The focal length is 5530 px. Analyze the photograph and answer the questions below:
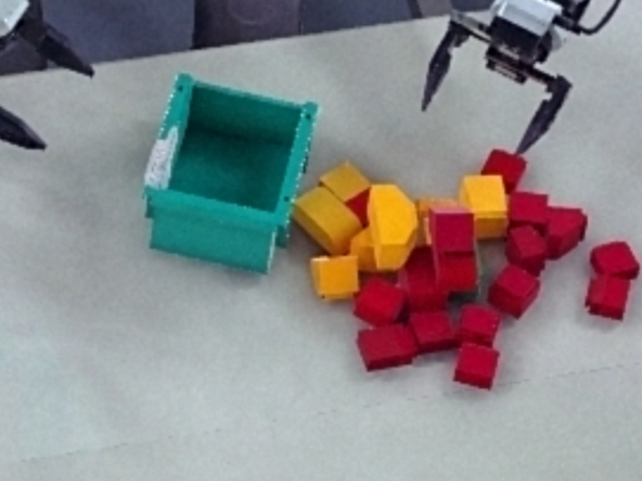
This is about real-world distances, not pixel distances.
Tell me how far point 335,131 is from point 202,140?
11.4cm

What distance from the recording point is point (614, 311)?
14.891ft

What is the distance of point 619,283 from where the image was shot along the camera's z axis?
4551 mm

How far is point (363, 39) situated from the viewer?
471.5 centimetres

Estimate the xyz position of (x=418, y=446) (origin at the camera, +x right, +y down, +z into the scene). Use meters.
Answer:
(0.078, 0.165, 4.440)

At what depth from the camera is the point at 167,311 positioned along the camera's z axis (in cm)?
450.1

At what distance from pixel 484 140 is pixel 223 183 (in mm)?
230

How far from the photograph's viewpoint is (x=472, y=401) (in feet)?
14.684

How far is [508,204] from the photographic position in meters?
4.594

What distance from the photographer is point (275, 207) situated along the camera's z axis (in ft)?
15.034

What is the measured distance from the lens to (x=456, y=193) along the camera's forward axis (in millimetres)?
4616

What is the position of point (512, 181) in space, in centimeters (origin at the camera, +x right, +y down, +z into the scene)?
(16.0, -4.9, 461.0)

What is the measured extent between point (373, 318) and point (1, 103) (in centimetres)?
37.7
